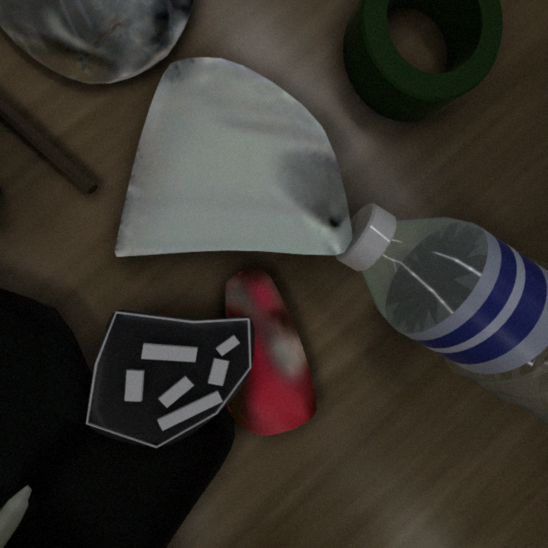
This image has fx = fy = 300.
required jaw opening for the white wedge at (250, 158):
8.0 cm
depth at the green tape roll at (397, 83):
12.8 cm
